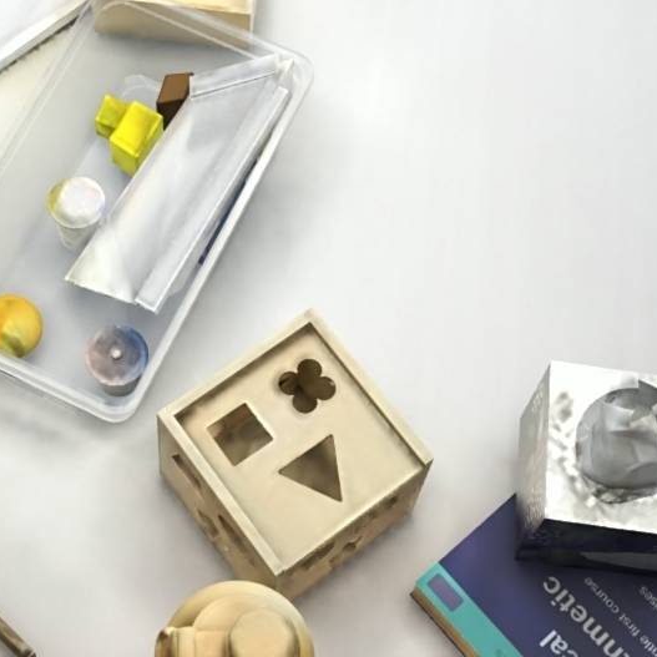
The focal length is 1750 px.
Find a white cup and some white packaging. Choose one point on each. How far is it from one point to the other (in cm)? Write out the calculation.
White cup: pixel (69, 212), depth: about 138.2 cm
White packaging: pixel (121, 258), depth: about 136.1 cm
Difference in the image plane: about 5.5 cm
Depth difference = 138.2 - 136.1 = 2.1 cm
Straight-line distance = sqrt(difference in the image plane^2 + depth difference^2) = sqrt(5.5^2 + 2.1^2) = 5.9 cm
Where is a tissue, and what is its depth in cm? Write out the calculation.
Location: (633, 458)
Edge pixels: (615, 488), (649, 380)
Apparent size = sqrt((649 - 615)^2 + (488 - 380)^2) = 113 px
Physical size: about 7.6 cm
Depth = focal length * physical size / apparent size = 1750 * 7.6 / 113 = 117.7 cm
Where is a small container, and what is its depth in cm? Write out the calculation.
Location: (120, 365)
Edge pixels: (100, 387), (130, 327)
Apparent size = sqrt((130 - 100)^2 + (387 - 327)^2) = 67 px
Physical size: about 5.5 cm
Depth = focal length * physical size / apparent size = 1750 * 5.5 / 67 = 143.7 cm
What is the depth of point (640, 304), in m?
1.413
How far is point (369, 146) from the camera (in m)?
1.477
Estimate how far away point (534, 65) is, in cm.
151.0
